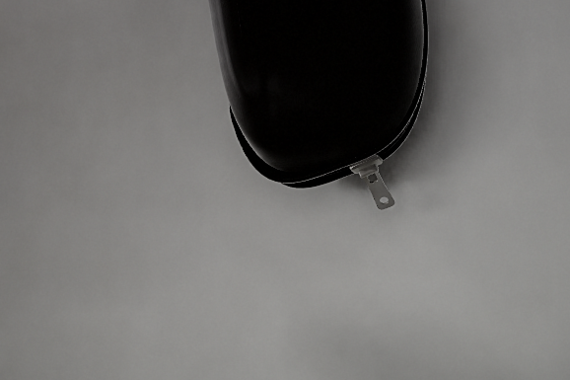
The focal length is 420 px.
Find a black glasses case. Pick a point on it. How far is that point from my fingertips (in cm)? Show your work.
Where the fingertips would meet: pixel (236, 345), depth ≈ 9.8 cm
Black glasses case: pixel (291, 22), depth ≈ 11.5 cm
Forward = object depth − fingertip depth = 11.5 − 9.8 = 1.7 cm
Right of the fingertips ≈ 1.2 cm
Down from the fingertips ≈ -8.2 cm
Distance = √(forward² + right² + down²) = √(1.7² + 1.2² + (-8.2)²) = 8.5 cm
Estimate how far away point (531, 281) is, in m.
0.136
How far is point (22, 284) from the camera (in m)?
0.217
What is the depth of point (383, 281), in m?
0.153
